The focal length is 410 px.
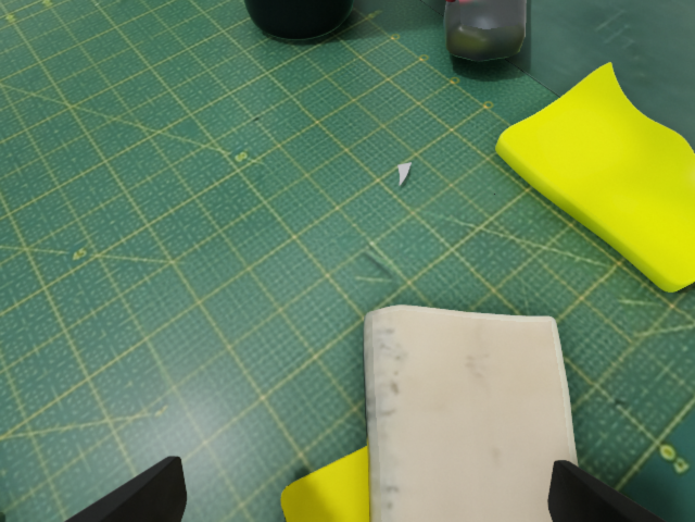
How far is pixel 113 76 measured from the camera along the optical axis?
0.243 metres

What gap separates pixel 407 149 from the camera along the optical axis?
21.0cm

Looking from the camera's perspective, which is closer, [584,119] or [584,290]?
[584,290]

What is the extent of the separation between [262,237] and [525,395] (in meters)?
0.126

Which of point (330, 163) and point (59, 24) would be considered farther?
point (59, 24)

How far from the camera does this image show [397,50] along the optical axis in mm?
244

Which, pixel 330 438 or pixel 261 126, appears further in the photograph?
pixel 261 126

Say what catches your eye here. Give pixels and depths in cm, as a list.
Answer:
- neon yellow cloth (619, 161): 19.3 cm

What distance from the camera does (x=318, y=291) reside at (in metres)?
0.176

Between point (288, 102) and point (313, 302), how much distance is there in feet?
0.396

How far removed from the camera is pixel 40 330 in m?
0.173

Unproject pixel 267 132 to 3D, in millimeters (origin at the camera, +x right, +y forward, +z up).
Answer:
(-43, 219, 69)

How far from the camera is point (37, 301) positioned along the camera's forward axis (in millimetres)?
179

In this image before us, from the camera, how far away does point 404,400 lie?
0.462 feet

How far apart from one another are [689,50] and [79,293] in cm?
34.7

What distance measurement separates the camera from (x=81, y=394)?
0.527ft

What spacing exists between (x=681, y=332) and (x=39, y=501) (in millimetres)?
250

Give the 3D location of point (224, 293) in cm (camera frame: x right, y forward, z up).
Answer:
(-5.4, 17.8, -1.4)
